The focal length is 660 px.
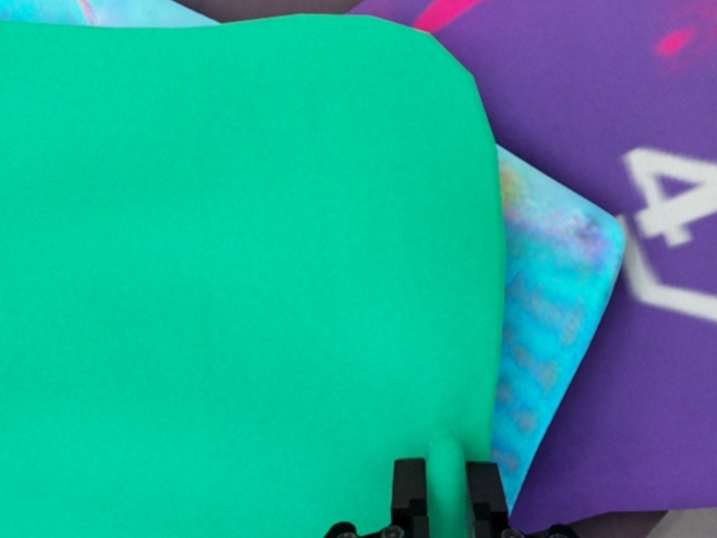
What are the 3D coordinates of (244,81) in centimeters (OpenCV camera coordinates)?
(-3.6, -6.0, 21.5)

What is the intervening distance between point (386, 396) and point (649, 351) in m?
0.075

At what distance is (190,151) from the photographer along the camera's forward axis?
0.236m

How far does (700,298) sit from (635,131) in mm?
49

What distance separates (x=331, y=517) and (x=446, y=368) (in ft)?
0.221

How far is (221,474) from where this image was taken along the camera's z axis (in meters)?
0.243

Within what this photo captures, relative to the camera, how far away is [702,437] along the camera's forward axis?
6.91 inches

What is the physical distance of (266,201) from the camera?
0.213m

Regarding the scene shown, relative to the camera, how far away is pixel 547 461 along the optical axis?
201mm

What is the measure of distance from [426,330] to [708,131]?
9.1cm

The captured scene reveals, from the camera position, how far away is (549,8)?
7.28 inches

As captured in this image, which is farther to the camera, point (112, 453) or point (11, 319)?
point (11, 319)

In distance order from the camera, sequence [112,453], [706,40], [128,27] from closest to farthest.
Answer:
1. [706,40]
2. [128,27]
3. [112,453]

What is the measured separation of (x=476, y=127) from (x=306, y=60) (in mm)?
60

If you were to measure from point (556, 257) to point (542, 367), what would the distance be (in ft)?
0.100

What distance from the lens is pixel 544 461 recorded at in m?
0.201

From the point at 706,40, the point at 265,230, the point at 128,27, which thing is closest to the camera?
the point at 706,40

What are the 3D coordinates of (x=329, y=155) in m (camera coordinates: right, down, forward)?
(-0.008, -0.033, 0.194)

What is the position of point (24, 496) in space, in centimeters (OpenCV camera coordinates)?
(-14.8, 10.1, 31.4)

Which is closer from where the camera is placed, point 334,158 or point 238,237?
point 334,158

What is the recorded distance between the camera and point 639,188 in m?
0.177

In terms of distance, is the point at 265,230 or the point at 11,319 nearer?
the point at 265,230

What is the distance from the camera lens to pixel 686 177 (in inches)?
6.69
